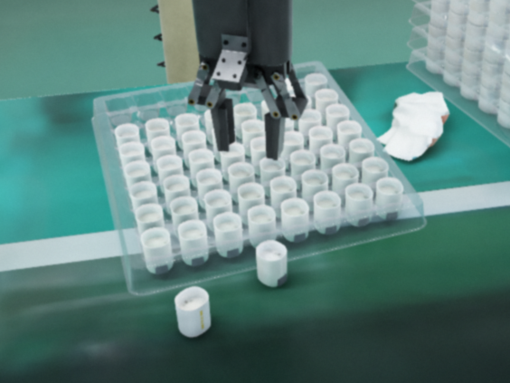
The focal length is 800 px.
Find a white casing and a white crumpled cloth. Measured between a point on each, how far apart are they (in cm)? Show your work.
White casing: at (197, 302), depth ≈ 74.0 cm
White crumpled cloth: at (431, 112), depth ≈ 100.4 cm
Difference in the image plane ≈ 30.9 cm
Depth difference = 100.4 - 74.0 = 26.4 cm
Total distance = sqrt(difference in the image plane^2 + depth difference^2) = sqrt(30.9^2 + 26.4^2) = 40.6 cm
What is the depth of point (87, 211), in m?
0.885
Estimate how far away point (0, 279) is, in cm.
79.7
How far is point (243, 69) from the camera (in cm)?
75.5
